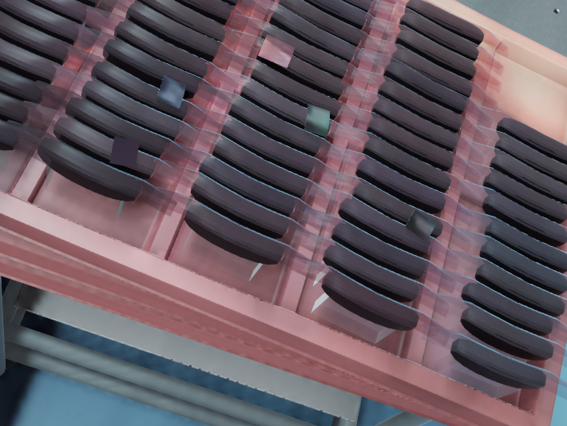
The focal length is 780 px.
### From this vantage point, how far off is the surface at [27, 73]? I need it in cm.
about 62.0 centimeters

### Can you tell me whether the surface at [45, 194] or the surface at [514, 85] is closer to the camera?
the surface at [45, 194]

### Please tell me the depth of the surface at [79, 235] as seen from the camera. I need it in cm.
about 61.6 centimeters

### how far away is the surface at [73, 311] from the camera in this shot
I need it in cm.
about 107.4 centimeters

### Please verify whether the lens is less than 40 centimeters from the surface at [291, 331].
no

